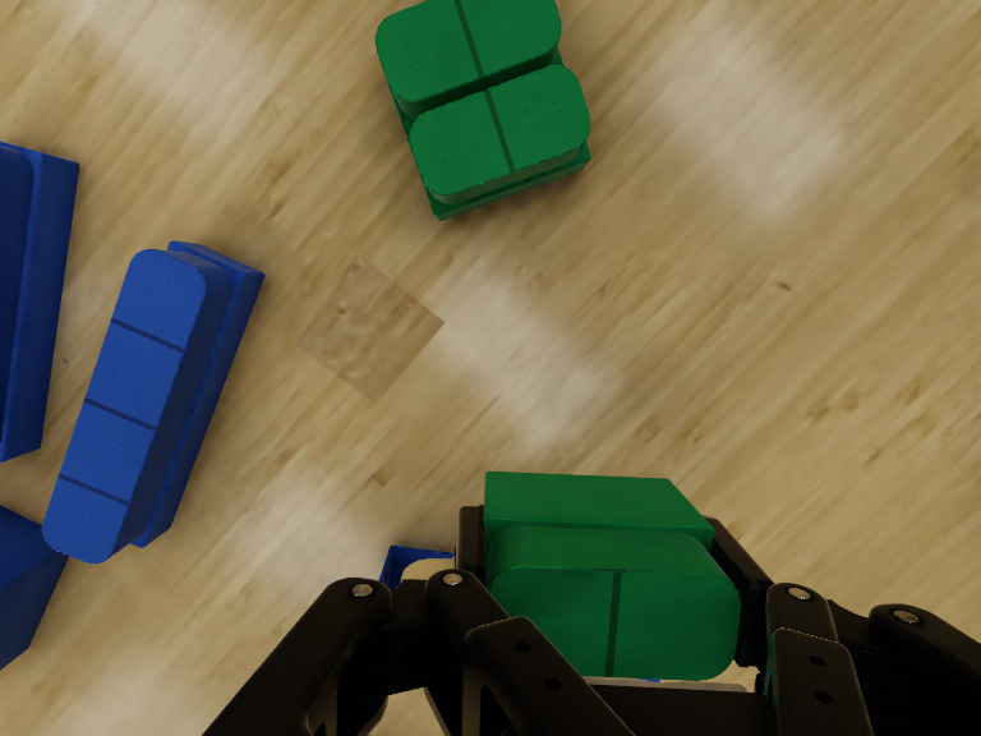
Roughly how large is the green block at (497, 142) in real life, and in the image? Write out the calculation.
Real size ≈ 6.0 cm
Edge pixels: (418, 171), (587, 110)
Size in pixels = √((587 - 418)² + (171 - 110)²) = 180 px
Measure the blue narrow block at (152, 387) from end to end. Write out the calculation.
Real size ≈ 12.9 cm
Edge pixels: (86, 563), (206, 246)
Size in pixels = √((206 - 86)² + (563 - 246)²) = 339 px
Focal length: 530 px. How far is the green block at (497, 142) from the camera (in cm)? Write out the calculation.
Distance = focal length · real size / size in pixels = 530 · 6.0 / 180 = 17.7 cm
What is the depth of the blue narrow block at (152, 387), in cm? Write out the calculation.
Distance = focal length · real size / size in pixels = 530 · 12.9 / 339 = 20.2 cm
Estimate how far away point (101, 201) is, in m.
0.22
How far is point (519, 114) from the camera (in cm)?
17.7
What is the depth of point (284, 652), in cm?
9.0
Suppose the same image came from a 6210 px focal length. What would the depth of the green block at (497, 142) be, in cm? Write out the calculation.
Distance = focal length · real size / size in pixels = 6210 · 6.0 / 180 = 207.0 cm
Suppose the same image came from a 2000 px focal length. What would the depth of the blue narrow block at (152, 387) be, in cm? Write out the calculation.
Distance = focal length · real size / size in pixels = 2000 · 12.9 / 339 = 76.1 cm
